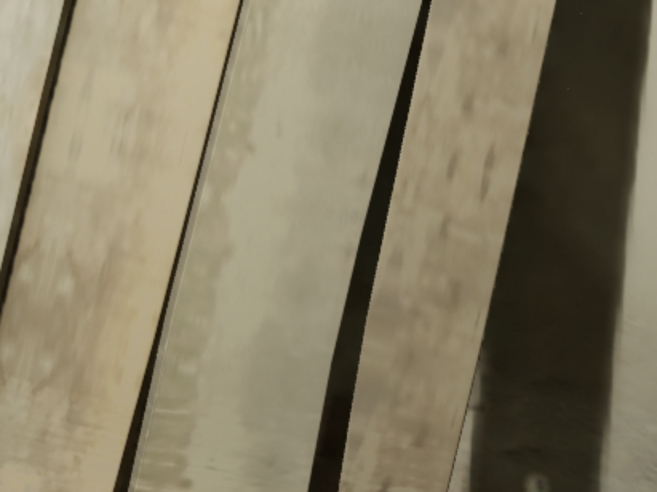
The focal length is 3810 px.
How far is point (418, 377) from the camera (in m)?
2.39
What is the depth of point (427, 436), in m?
2.40
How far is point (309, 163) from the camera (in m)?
2.38
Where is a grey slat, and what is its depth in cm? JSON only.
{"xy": [293, 184], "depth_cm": 238.0}
